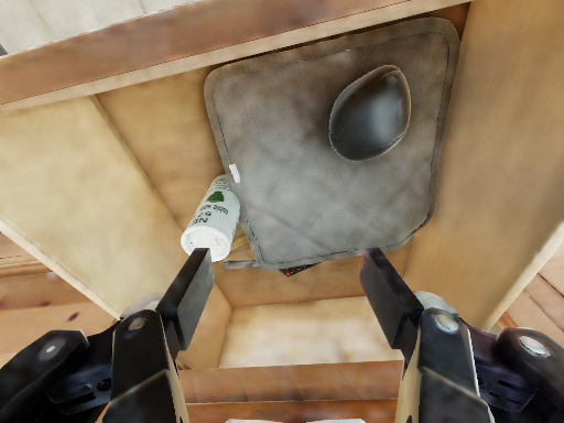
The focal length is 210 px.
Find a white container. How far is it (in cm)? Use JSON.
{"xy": [221, 204], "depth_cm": 19.8}
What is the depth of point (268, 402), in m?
0.181
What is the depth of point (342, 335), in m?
0.347
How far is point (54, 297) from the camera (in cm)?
32.2
